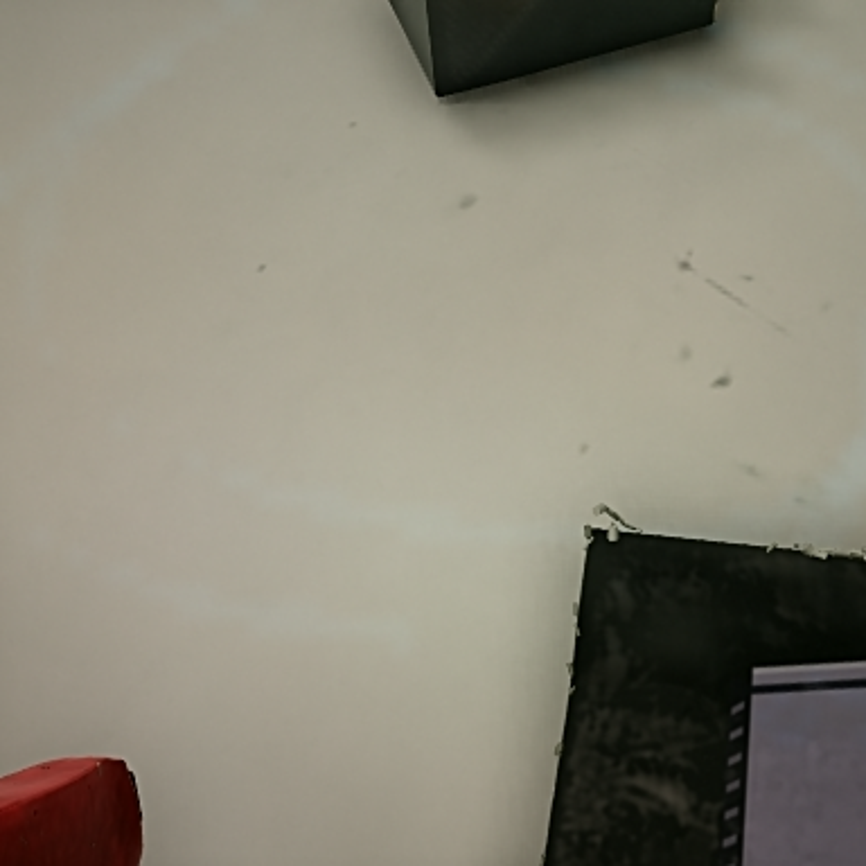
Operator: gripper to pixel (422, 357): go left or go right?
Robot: Left.
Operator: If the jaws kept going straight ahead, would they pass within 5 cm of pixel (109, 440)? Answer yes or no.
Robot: No.
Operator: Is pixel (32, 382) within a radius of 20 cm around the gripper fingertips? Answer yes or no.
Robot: Yes.
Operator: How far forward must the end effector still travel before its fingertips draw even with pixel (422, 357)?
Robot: 8.8 cm.
